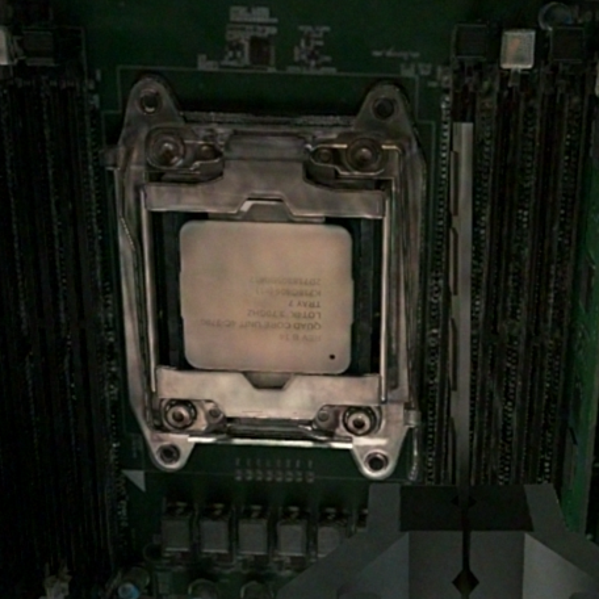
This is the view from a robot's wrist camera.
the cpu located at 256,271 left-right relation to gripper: left
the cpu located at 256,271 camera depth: 9.3 inches
